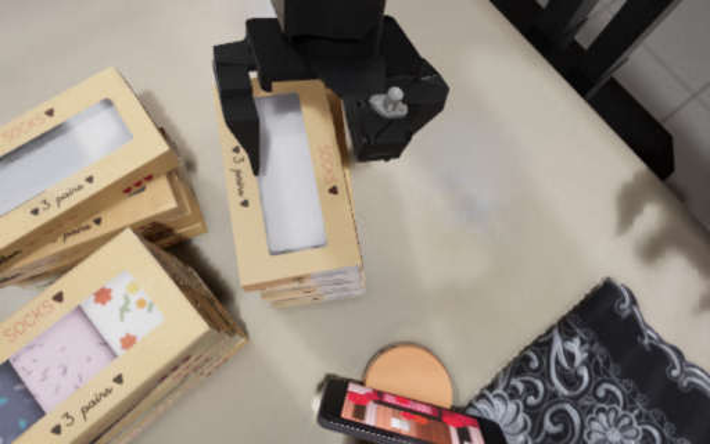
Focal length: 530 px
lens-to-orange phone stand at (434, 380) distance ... 52.2 cm
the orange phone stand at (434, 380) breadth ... 4.9 cm
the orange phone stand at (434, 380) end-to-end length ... 8.1 cm
